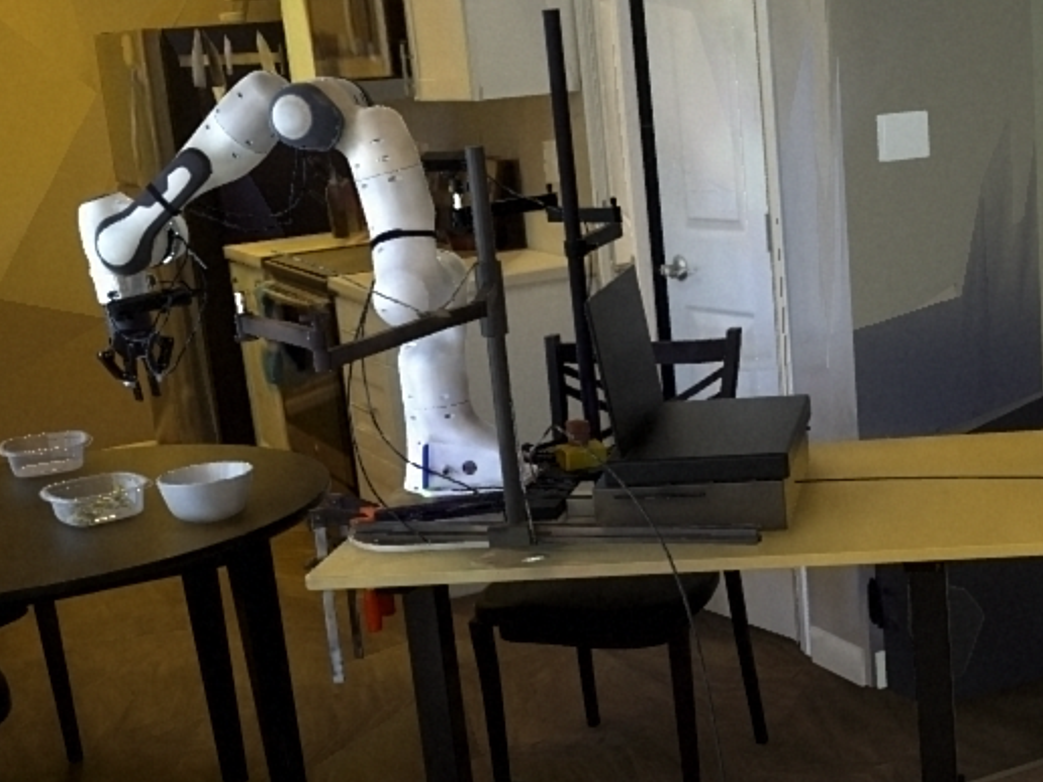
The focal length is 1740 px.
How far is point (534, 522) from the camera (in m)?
2.710
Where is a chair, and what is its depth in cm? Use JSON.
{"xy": [560, 613], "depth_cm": 334.8}
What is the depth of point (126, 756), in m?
3.962
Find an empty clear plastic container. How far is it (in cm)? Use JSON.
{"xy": [55, 455], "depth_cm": 345.0}
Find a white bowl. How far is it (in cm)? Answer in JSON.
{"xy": [201, 498], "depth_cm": 293.7}
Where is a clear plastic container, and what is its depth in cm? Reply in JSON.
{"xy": [89, 496], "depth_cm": 314.2}
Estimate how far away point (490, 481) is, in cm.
289.0
